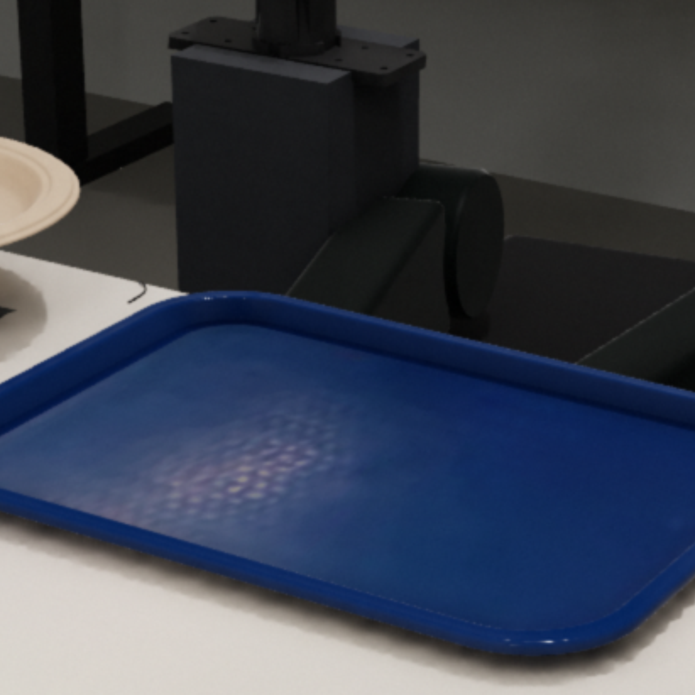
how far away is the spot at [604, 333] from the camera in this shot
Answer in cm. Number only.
231
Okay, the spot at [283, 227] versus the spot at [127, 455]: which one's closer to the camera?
spot at [127, 455]
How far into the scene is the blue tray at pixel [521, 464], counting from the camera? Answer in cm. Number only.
145
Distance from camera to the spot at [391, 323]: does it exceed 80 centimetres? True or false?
true
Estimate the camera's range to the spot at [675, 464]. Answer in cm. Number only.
145
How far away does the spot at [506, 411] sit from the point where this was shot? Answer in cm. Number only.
152
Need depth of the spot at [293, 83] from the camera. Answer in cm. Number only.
211
